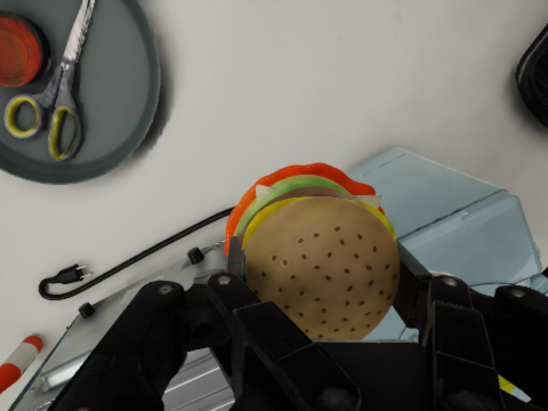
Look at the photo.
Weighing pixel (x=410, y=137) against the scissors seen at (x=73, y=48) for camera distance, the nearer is the scissors seen at (x=73, y=48).
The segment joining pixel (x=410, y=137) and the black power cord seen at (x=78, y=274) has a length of 18 inches.
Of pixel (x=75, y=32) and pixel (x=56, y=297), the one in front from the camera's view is pixel (x=75, y=32).
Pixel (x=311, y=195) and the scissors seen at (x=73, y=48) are 14 inches apart.
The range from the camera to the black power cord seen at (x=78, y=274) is 18 inches.
